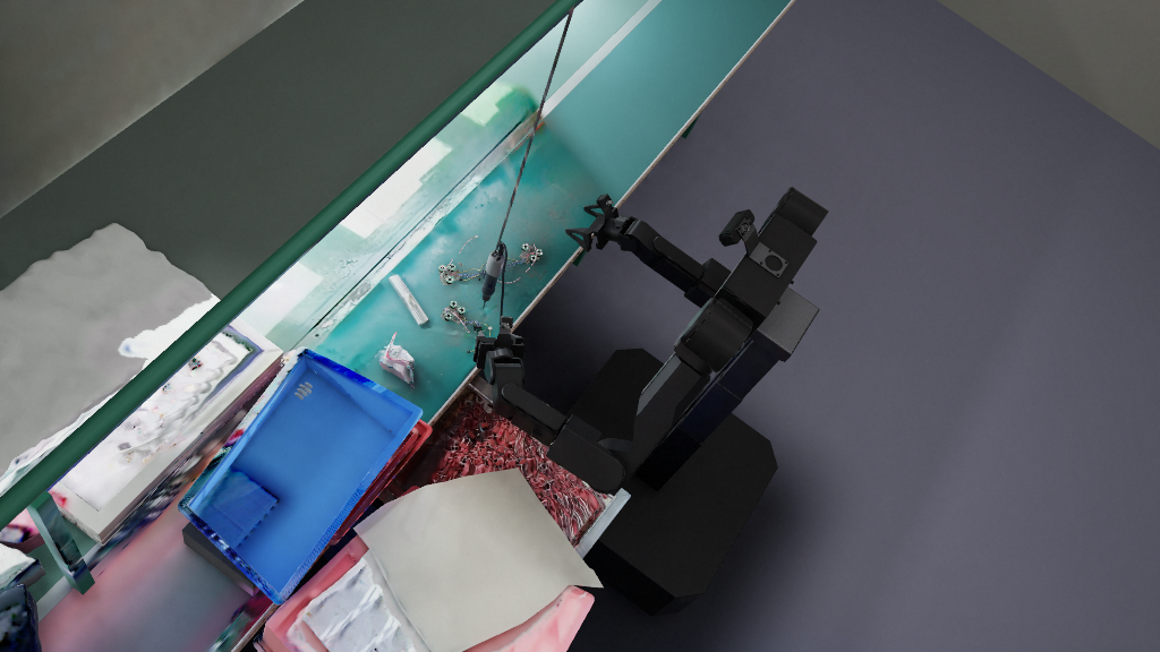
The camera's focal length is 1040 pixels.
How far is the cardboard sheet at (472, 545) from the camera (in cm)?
217.1
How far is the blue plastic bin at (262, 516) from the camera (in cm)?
200.2
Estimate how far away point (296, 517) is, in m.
2.069
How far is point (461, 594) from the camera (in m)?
2.023
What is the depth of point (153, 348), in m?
1.711
